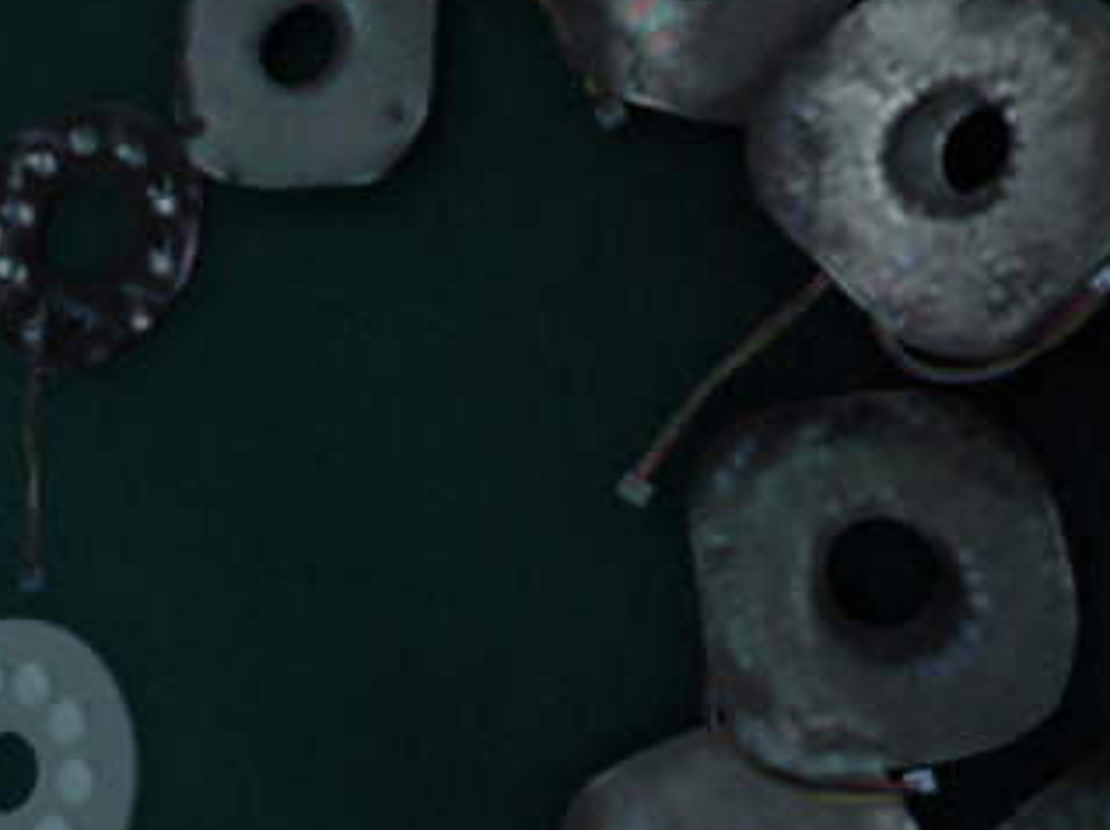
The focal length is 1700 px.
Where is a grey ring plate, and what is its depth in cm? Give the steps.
Location: (915, 267)
Opposite edges: (848, 14), (1095, 311)
Apparent size = √((1095 − 848)² + (311 − 14)²) = 386 px
True size ≈ 6.3 cm
Distance from the camera = focal length × true size ÷ apparent size = 1700 × 6.3 ÷ 386 = 27.7 cm
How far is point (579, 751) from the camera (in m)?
0.288
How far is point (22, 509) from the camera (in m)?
0.344
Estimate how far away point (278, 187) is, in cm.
33.3
